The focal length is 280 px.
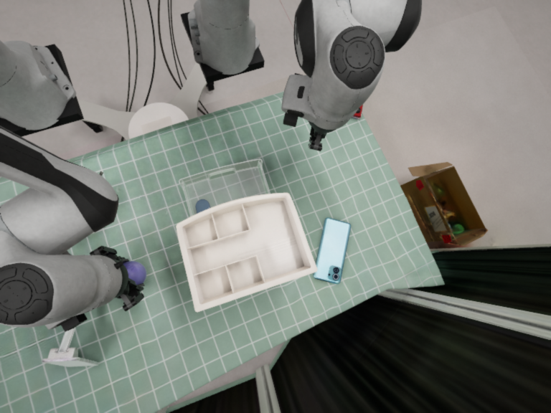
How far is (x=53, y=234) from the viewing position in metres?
0.366

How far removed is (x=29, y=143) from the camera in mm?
332

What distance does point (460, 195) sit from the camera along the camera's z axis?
138.1 centimetres

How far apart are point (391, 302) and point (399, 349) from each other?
17.5 centimetres

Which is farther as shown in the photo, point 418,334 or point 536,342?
point 418,334

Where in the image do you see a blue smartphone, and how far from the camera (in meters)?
(336,232), 0.739 meters

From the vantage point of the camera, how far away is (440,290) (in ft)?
2.358

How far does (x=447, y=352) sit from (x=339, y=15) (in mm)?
608

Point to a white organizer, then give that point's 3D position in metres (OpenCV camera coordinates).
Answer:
(260, 230), at (-0.028, 0.046, 0.533)

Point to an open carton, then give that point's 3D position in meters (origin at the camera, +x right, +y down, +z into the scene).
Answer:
[436, 215], at (0.769, 0.043, 1.338)

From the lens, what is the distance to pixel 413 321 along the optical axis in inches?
26.64

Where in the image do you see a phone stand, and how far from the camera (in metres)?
(64, 355), 0.540 metres

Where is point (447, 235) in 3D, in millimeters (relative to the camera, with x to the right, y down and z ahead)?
(812, 137, 1323)

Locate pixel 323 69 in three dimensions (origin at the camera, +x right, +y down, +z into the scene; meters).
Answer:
(0.063, -0.179, 0.364)

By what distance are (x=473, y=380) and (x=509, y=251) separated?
797 mm

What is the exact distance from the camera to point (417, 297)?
708mm

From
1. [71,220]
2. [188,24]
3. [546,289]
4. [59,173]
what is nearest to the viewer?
[59,173]

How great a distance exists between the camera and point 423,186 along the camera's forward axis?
52.89 inches

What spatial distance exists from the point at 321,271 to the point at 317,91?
17.97 inches

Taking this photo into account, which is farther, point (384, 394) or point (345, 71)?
point (384, 394)

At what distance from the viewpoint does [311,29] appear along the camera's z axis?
383mm
